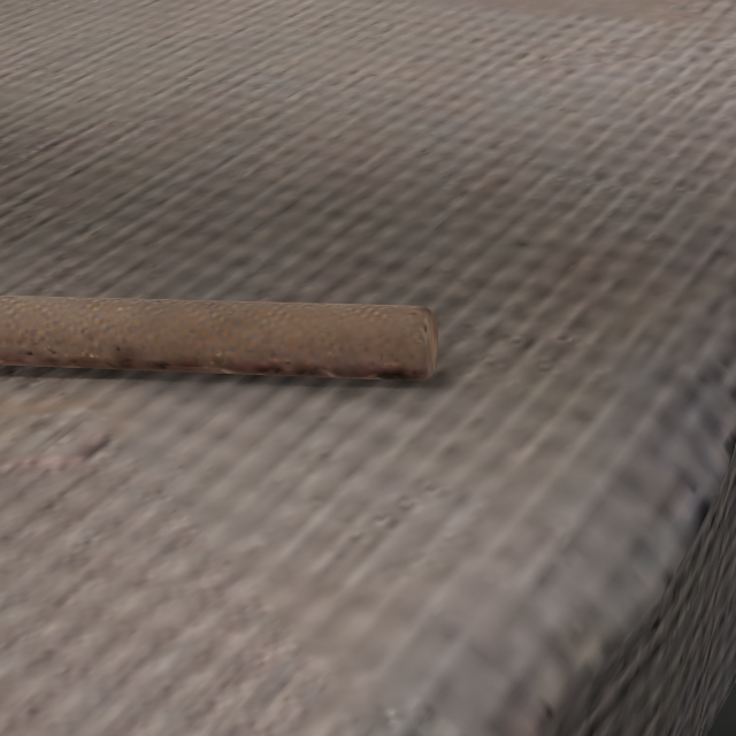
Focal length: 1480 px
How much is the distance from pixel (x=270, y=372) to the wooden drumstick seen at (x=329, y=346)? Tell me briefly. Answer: It comes to 1.6 centimeters.
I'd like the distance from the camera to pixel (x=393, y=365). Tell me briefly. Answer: Depth: 30.0 centimeters.
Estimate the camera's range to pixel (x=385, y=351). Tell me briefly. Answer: Its depth is about 29.9 centimeters.
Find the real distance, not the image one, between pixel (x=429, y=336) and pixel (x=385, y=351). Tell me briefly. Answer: roughly 1.0 centimeters
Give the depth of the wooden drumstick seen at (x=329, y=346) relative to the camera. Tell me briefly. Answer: The depth is 30.2 centimeters.
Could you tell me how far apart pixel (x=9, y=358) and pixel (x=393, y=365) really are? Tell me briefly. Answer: 8.8 centimeters
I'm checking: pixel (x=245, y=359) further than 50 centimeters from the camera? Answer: no
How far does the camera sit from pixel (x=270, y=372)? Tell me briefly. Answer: The depth is 31.0 centimeters.
